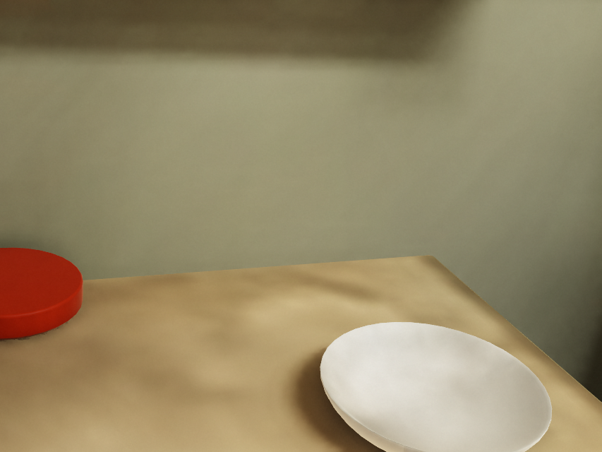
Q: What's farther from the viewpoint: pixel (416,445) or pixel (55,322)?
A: pixel (55,322)
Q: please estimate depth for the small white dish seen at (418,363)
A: about 40.6 cm
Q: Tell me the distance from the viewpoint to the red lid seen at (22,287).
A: about 41.2 cm
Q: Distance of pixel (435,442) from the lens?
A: about 35.5 cm
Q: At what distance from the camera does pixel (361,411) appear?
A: about 36.4 cm
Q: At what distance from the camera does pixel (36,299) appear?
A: about 40.3 cm
